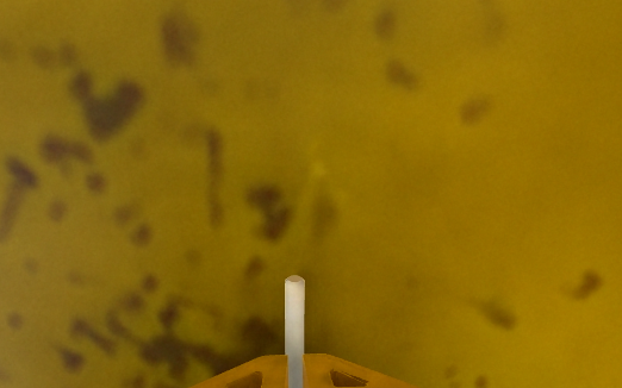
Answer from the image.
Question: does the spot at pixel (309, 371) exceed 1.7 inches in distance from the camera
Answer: yes

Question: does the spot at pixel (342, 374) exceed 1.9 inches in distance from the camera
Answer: yes

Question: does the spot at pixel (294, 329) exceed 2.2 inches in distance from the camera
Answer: yes

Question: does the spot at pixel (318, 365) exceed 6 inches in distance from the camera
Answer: no

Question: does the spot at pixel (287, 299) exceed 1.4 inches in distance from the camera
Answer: yes

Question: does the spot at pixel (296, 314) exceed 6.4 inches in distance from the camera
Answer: no

